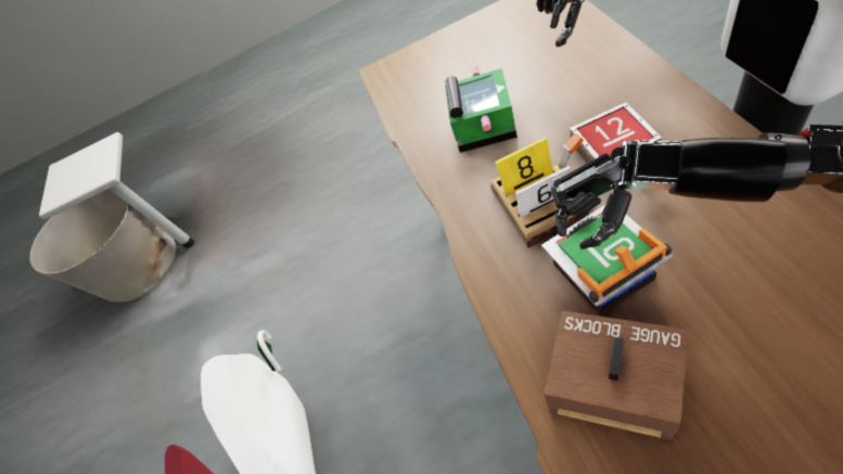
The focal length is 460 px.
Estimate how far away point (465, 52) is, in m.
1.333
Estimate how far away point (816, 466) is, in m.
0.636
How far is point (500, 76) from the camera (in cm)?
109.0
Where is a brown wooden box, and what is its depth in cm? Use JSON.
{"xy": [600, 376], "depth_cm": 66.7}
